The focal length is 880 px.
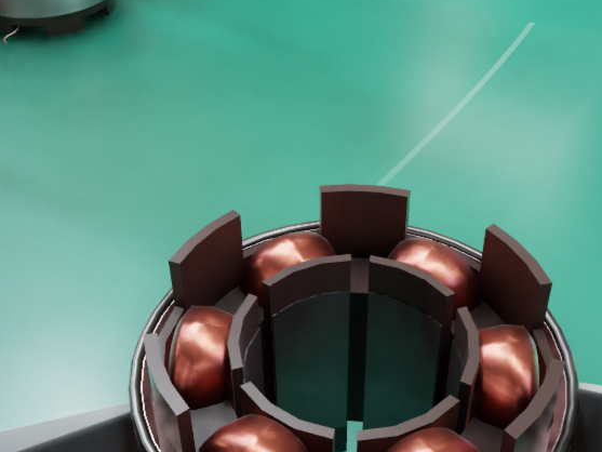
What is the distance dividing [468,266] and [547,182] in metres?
0.114

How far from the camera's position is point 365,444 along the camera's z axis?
7.9 centimetres

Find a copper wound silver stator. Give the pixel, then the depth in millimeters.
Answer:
[320, 301], 100 millimeters

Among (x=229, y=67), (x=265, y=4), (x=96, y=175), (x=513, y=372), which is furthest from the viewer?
(x=265, y=4)

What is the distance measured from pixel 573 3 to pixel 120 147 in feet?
0.497

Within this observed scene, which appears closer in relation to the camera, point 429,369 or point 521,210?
point 429,369

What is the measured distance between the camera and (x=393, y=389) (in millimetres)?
108

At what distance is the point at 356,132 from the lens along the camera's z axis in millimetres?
222

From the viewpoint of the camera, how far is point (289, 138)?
0.220 meters

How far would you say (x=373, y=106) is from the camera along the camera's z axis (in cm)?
23.1

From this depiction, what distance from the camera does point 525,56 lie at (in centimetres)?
25.0

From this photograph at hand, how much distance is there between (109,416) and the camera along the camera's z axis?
8.4 centimetres

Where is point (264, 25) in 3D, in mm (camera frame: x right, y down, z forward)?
(-11, -61, 268)

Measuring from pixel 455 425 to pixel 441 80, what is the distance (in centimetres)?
16.9

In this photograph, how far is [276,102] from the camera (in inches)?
9.20

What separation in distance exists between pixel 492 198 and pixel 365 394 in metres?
0.100

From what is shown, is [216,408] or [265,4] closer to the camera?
[216,408]

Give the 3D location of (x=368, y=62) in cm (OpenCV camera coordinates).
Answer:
(1.9, -4.7, 24.9)
